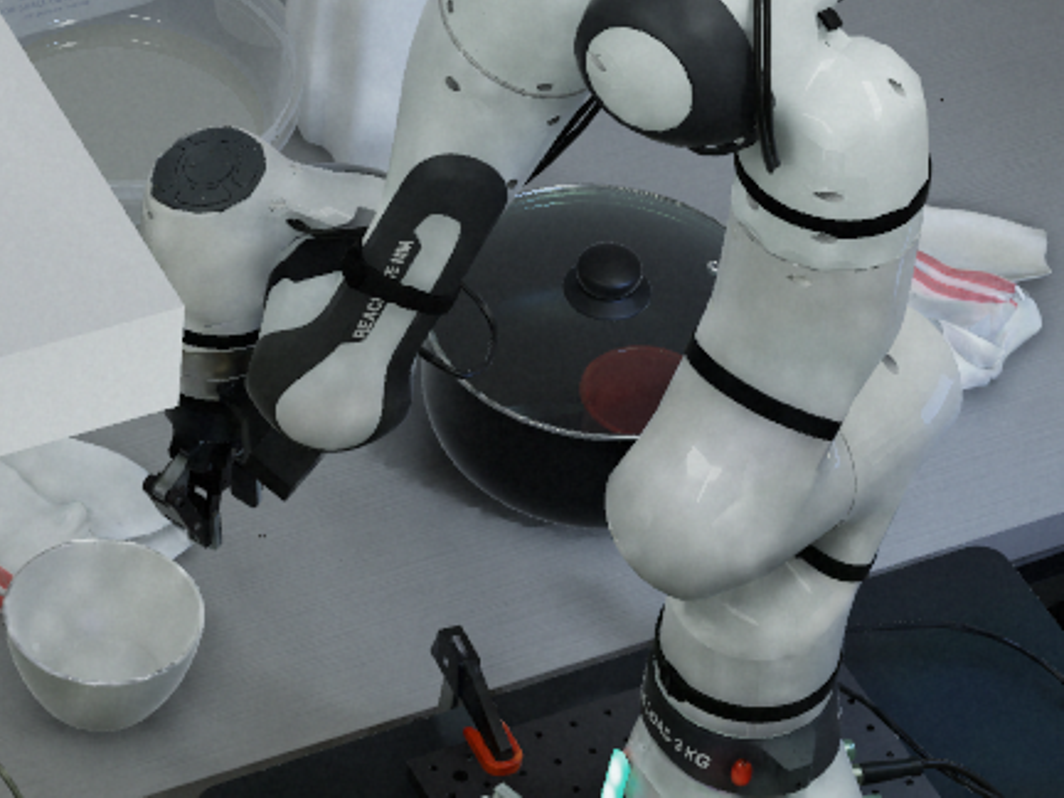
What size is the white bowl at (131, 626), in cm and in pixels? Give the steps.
Actual span ≈ 13.2 cm
Opposite edges: (32, 556), (169, 694)
Apparent span = √((169 - 32)² + (694 - 556)²) = 194 px
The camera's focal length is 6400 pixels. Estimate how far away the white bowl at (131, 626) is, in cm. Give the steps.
Distance = focal length × actual span / apparent span = 6400 × 13.2 / 194 = 435.5 cm
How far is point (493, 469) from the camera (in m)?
4.301
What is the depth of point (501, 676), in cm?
423.2
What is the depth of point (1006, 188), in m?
4.602
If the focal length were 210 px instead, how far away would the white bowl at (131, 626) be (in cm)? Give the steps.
Distance = focal length × actual span / apparent span = 210 × 13.2 / 194 = 14.3 cm
